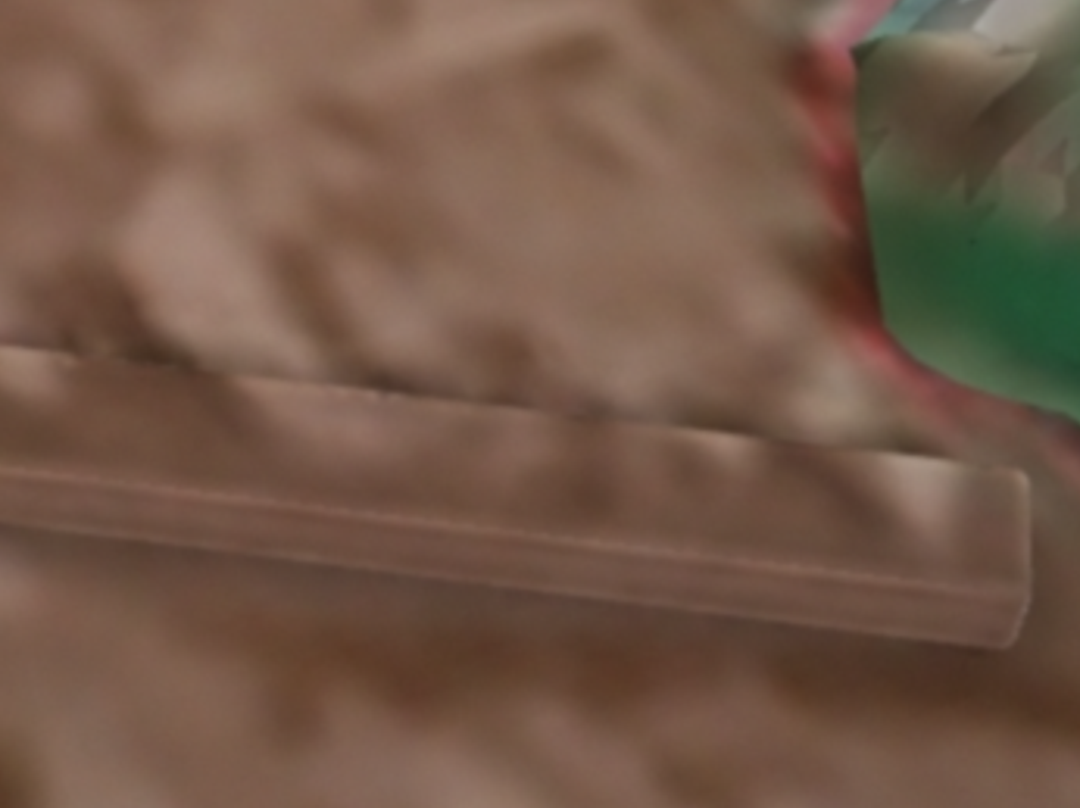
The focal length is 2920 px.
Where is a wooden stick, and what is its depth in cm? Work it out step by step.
Position in the image: (316, 506)
Opposite edges: (381, 570), (403, 393)
Size in the image = √((403 - 381)² + (570 - 393)²) = 178 px
Real size ≈ 1.0 cm
Distance from the camera = focal length × real size / size in the image = 2920 × 1.0 / 178 = 16.4 cm
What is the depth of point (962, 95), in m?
0.180
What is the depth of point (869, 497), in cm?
16.0
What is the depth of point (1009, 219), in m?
0.177
